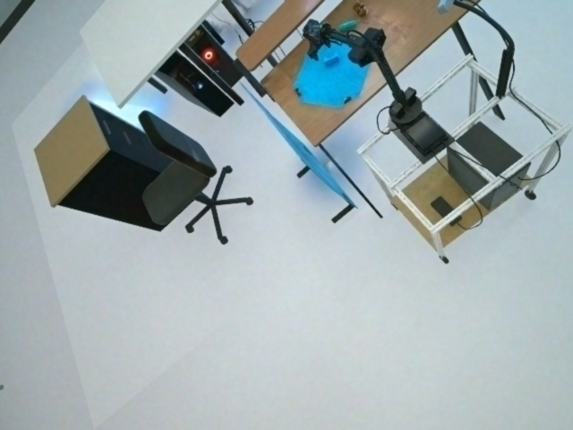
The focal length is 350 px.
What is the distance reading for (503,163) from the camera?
131.5 centimetres

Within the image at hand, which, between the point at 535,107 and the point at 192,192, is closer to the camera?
the point at 535,107

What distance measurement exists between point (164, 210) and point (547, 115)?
1.783m

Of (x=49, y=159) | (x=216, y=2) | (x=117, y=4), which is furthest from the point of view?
(x=117, y=4)

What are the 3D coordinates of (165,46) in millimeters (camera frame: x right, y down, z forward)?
(-665, -926, 1943)

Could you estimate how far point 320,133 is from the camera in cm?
139.4

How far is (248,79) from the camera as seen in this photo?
1554mm

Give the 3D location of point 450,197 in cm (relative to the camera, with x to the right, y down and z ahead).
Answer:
(76.4, -8.1, 165.0)

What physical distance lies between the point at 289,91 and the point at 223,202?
102.7 centimetres

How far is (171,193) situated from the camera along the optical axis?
2.023 metres

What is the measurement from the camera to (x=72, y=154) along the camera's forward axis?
1.941m

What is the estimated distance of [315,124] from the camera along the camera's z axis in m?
1.412

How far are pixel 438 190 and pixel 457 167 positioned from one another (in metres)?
0.217

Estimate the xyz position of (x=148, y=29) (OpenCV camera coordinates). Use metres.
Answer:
(-0.800, -1.075, 2.047)

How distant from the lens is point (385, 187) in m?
1.637

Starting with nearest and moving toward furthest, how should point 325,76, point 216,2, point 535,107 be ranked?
point 535,107, point 325,76, point 216,2

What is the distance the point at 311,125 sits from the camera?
1.420m

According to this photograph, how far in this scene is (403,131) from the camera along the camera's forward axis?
121.9cm

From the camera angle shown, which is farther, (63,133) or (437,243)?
(63,133)

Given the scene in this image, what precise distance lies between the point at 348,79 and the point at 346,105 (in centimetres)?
11.0

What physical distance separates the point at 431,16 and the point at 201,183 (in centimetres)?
131.6

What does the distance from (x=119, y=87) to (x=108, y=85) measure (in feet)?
0.341

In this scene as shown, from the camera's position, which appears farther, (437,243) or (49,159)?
(49,159)
